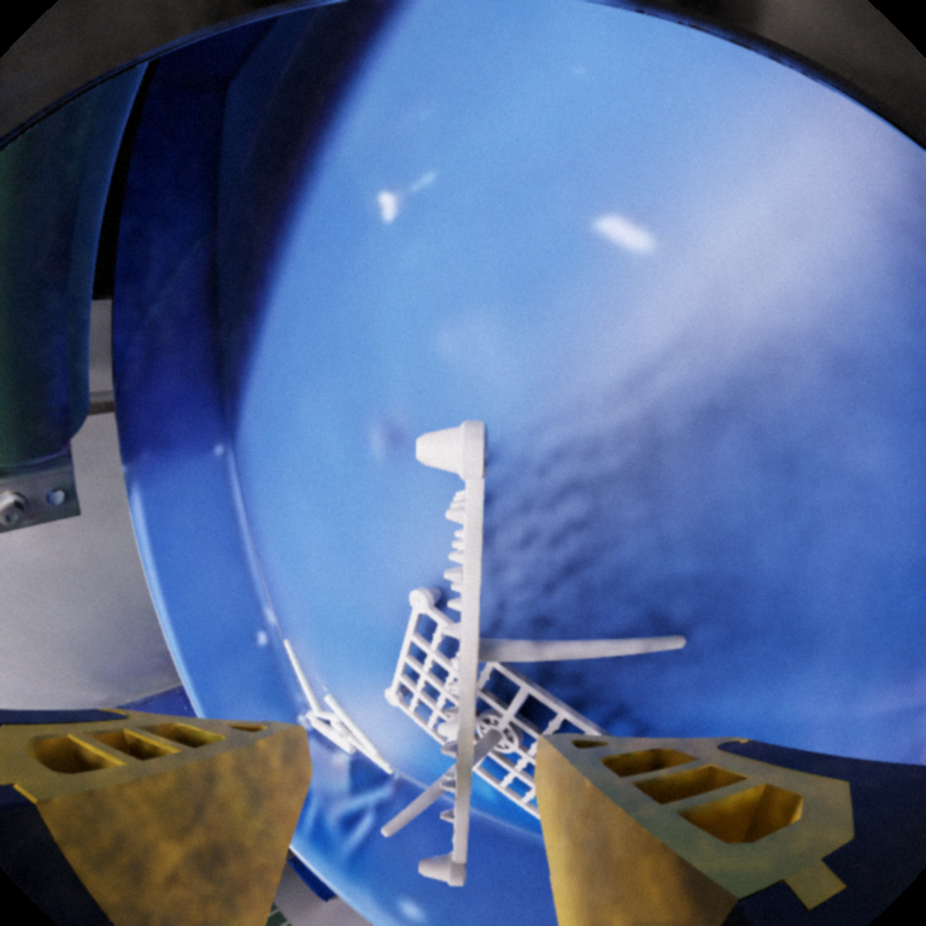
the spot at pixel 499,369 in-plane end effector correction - 19 millimeters to the right, then 83 millimeters up
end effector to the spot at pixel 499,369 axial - 42 millimeters
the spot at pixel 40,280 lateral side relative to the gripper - left
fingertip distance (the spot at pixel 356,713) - 162 millimeters
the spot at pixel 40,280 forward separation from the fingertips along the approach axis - 24 millimeters
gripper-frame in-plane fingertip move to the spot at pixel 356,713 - 49 millimeters to the left, then 76 millimeters down
